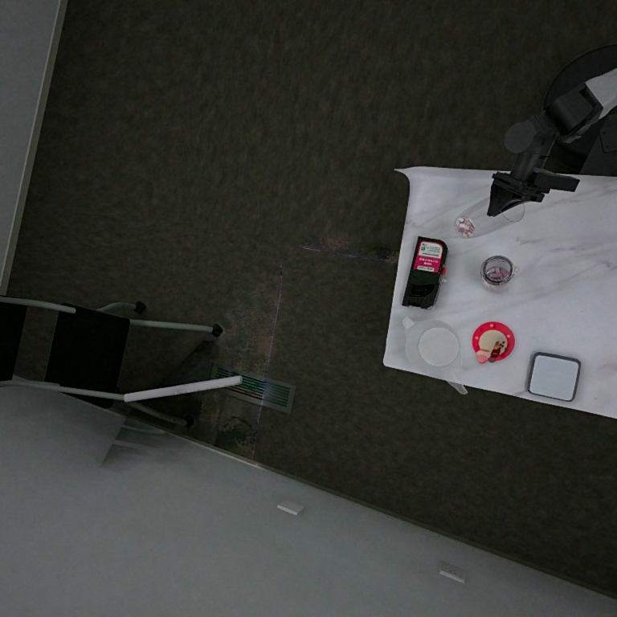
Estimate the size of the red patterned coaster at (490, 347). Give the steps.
True size ≈ 11.4 cm
Edges: (486, 322), (499, 360)
Size in pixels = √((499 − 486)² + (360 − 322)²) = 40 px
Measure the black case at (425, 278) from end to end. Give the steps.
True size ≈ 20.9 cm
Edges: (419, 307), (435, 239)
Size in pixels = √((435 − 419)² + (307 − 239)²) = 70 px
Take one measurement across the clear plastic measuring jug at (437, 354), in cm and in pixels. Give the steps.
True size ≈ 15.7 cm
Edges: (408, 358), (461, 352)
Size in pixels = √((461 − 408)² + (358 − 352)²) = 53 px
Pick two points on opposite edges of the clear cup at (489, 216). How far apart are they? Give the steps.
True size ≈ 8.3 cm
Edges: (482, 199), (495, 231)
Size in pixels = √((495 − 482)² + (231 − 199)²) = 35 px
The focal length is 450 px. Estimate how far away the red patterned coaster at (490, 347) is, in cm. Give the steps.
Distance from the camera = focal length × true size ÷ size in pixels = 450 × 11.4 ÷ 40 = 128.2 cm
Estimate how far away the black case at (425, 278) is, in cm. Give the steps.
Distance from the camera = focal length × true size ÷ size in pixels = 450 × 20.9 ÷ 70 = 134.4 cm
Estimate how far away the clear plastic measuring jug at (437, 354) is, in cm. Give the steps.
Distance from the camera = focal length × true size ÷ size in pixels = 450 × 15.7 ÷ 53 = 133.3 cm
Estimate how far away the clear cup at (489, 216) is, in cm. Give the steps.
Distance from the camera = focal length × true size ÷ size in pixels = 450 × 8.3 ÷ 35 = 106.7 cm
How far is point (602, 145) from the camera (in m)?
1.236
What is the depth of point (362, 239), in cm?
223.0
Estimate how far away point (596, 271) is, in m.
1.223
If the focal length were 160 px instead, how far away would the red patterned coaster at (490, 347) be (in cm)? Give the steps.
Distance from the camera = focal length × true size ÷ size in pixels = 160 × 11.4 ÷ 40 = 45.6 cm
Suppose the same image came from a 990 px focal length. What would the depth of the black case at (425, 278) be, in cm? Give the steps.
Distance from the camera = focal length × true size ÷ size in pixels = 990 × 20.9 ÷ 70 = 295.6 cm
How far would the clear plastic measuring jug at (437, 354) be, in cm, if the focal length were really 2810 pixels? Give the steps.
Distance from the camera = focal length × true size ÷ size in pixels = 2810 × 15.7 ÷ 53 = 832.4 cm
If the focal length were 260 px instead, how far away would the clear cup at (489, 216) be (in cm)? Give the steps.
Distance from the camera = focal length × true size ÷ size in pixels = 260 × 8.3 ÷ 35 = 61.7 cm
